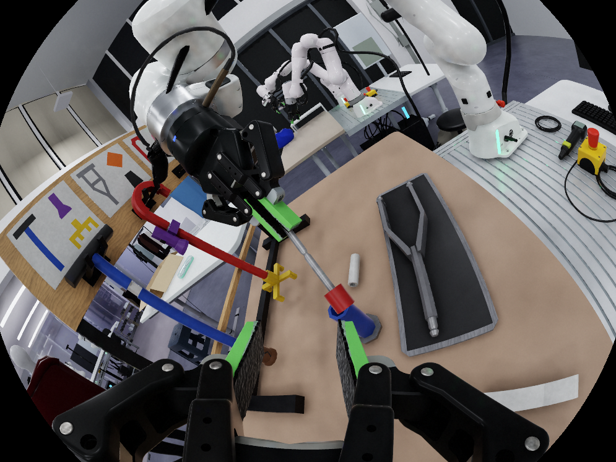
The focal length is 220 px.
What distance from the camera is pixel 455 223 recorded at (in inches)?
12.23

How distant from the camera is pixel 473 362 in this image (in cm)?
17.7

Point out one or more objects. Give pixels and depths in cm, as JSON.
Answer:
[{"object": "crook stick", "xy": [245, 265], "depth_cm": 40.7}, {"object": "grey forked bar", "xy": [429, 311], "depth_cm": 23.9}, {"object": "open cardboard box", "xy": [171, 261], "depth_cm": 143.6}, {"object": "red cylinder", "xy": [338, 292], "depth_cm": 18.7}]

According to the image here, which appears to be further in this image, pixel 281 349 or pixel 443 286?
pixel 281 349

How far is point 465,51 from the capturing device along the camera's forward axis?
0.27m

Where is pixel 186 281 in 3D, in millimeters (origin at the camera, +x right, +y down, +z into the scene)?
(-645, 267, 1054)

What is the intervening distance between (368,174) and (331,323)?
41.4 centimetres

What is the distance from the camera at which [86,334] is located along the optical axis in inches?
6.35

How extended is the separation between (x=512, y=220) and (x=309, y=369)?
0.40m

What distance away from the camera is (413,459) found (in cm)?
13.6

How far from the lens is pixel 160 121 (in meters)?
0.20

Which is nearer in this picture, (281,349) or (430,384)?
(430,384)

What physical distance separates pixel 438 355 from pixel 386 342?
7.8 centimetres

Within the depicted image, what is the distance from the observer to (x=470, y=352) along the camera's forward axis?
0.19 m

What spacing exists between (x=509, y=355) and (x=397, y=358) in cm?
14.7

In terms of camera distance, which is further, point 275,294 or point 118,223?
point 275,294

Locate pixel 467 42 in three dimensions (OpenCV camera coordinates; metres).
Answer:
(0.324, -0.382, 0.256)

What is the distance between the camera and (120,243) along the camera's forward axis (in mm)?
262
